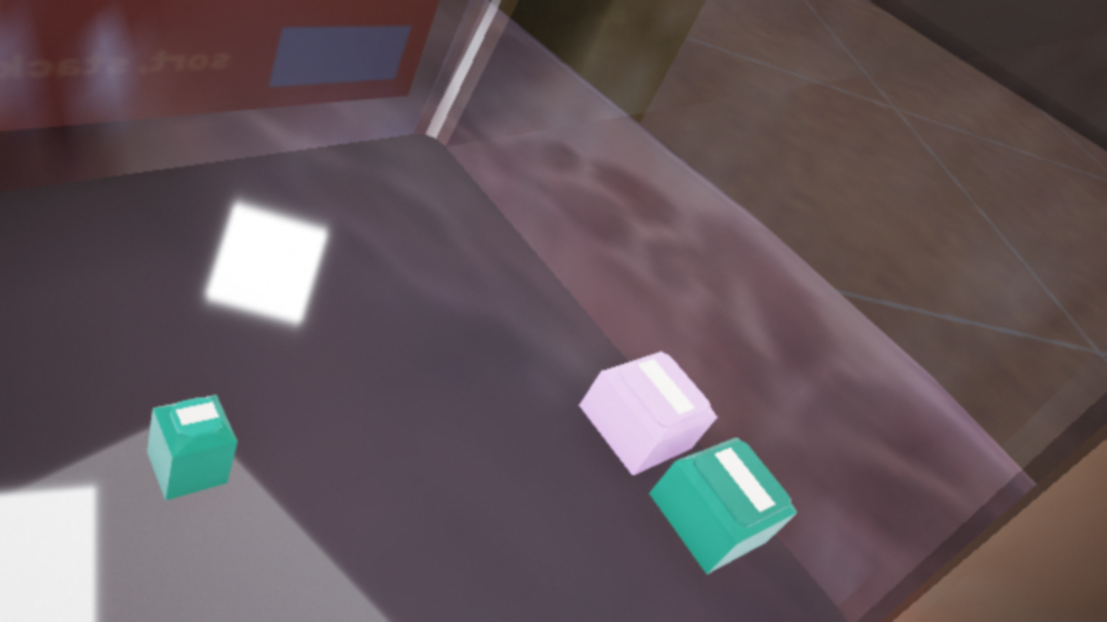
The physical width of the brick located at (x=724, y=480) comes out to two centimetres.
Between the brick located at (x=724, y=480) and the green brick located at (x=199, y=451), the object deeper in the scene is the brick.
